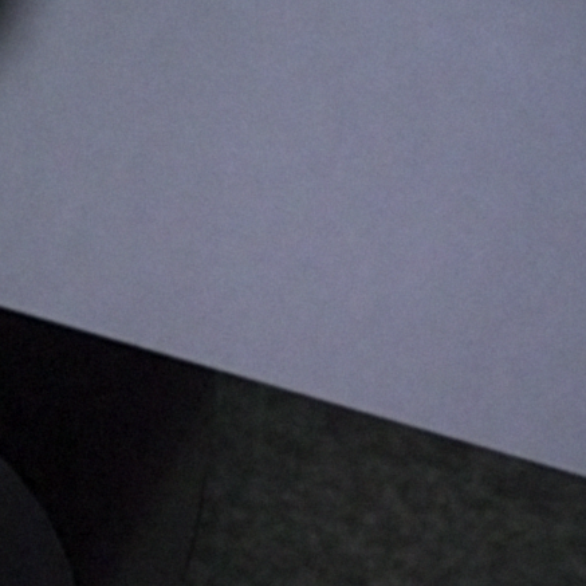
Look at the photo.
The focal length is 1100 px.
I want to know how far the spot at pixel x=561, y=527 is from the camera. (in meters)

roughly 0.91 meters

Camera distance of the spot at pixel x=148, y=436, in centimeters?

roughly 63 centimeters

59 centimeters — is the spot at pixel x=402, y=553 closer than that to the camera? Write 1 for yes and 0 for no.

0

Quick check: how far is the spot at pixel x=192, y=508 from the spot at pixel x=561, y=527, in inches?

roughly 13 inches

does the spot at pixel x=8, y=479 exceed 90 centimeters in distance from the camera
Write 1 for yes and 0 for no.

0

